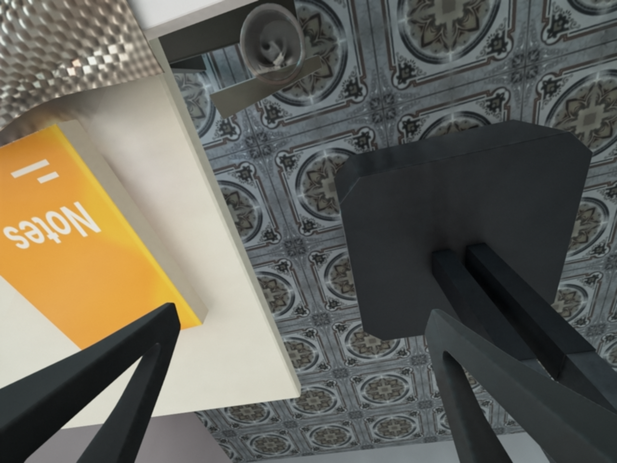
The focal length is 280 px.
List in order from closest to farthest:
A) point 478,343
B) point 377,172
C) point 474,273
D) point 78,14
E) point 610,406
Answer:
point 478,343 < point 78,14 < point 610,406 < point 377,172 < point 474,273

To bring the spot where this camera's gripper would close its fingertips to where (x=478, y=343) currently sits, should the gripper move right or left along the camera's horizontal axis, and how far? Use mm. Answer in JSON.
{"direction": "right", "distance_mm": 52}

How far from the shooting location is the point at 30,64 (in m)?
0.148

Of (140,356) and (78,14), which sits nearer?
(140,356)

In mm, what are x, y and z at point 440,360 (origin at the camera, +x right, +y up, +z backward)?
(47, -46, -100)

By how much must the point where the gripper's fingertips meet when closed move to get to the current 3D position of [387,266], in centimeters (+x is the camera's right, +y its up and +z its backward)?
(23.5, -7.0, -71.4)

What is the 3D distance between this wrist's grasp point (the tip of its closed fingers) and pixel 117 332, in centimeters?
6.2

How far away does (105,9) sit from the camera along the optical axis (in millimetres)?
135

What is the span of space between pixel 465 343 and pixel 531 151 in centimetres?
78.0

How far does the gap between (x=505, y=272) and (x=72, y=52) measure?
0.813 meters

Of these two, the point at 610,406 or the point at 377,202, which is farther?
the point at 377,202

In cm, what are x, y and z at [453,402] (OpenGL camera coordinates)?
(4.8, -5.6, -9.2)

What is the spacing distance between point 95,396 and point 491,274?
78.6 cm

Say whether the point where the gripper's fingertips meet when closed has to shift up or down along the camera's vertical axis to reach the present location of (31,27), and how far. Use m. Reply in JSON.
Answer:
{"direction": "up", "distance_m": 0.132}

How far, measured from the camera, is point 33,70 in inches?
5.90

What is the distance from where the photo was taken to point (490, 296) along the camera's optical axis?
702 millimetres

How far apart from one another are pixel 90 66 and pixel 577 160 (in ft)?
3.028

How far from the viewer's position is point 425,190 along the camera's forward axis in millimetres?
710

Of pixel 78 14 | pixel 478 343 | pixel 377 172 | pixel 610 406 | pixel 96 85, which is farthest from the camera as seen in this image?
pixel 377 172

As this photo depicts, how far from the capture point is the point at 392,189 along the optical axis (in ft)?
2.327

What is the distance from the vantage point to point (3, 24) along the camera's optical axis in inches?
5.25

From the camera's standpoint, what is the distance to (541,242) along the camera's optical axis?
782 millimetres

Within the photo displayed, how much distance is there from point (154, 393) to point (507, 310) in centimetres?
75.1

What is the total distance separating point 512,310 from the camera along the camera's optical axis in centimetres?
61.9

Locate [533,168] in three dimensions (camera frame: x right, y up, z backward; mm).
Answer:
(544, 153, -680)

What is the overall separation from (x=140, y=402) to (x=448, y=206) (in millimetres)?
774

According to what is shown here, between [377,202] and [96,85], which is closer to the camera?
[96,85]
